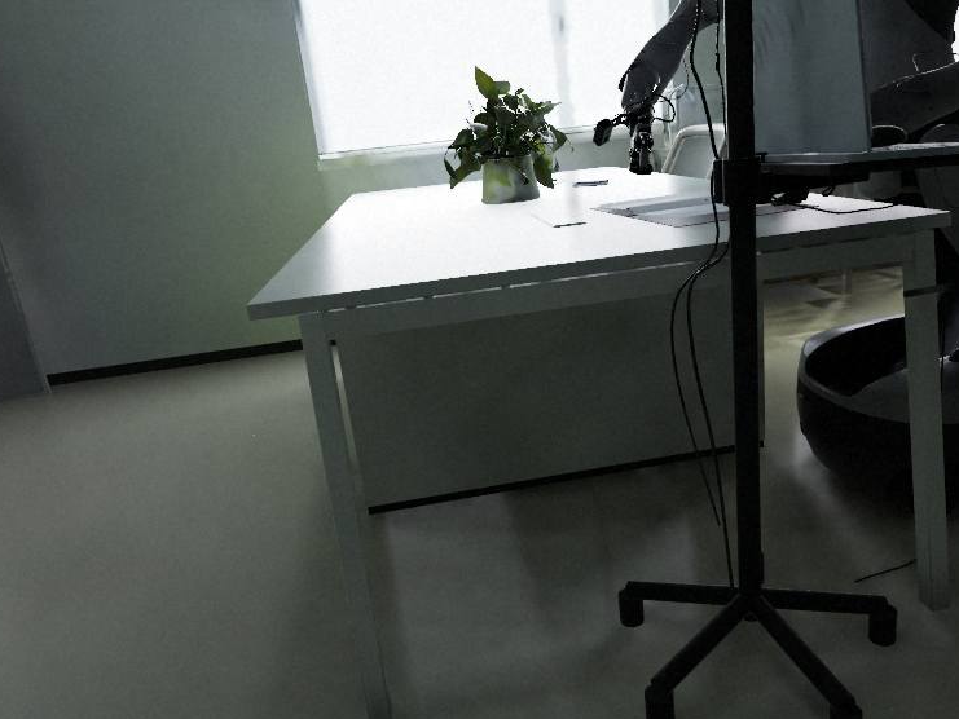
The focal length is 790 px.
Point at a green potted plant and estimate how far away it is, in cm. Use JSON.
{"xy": [515, 179], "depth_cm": 232.3}
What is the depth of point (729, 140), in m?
1.150
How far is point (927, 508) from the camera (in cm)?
145.9
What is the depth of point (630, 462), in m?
2.221
